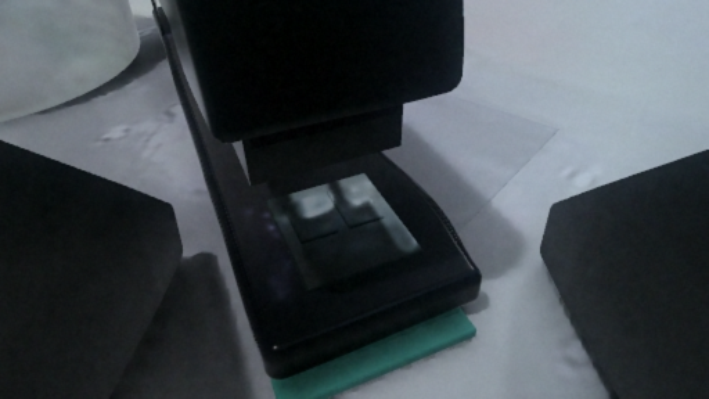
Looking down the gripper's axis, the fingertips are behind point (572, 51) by 10 centimetres.
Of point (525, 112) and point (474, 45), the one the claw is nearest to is point (525, 112).
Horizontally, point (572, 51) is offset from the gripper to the right.
